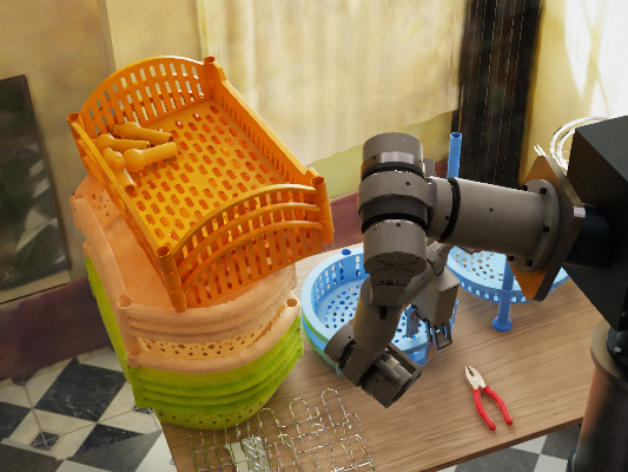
Input: So how far away from us is the orange tube at column 133, row 157 in this picture? Roughly is fine. Reply in plain English.
Output: The orange tube at column 133, row 157 is at a depth of 6 feet.
Input: Give me the depth of the orange crate at column 298, row 251. Roughly is fine. Reply in plain English.
Output: The orange crate at column 298, row 251 has a depth from the camera of 6 feet.
Input: Checking: how far is the spot at pixel column 22, row 77 from my camera right now? Roughly is fine. Reply in plain English.
Output: The range from the camera to the spot at pixel column 22, row 77 is 8 feet.
Input: How much is the distance from the green crate at column 178, row 398 to the orange crate at column 298, row 251? Roughly is fine. Reply in plain English.
Output: A string stretched from the green crate at column 178, row 398 to the orange crate at column 298, row 251 would measure 1 foot.
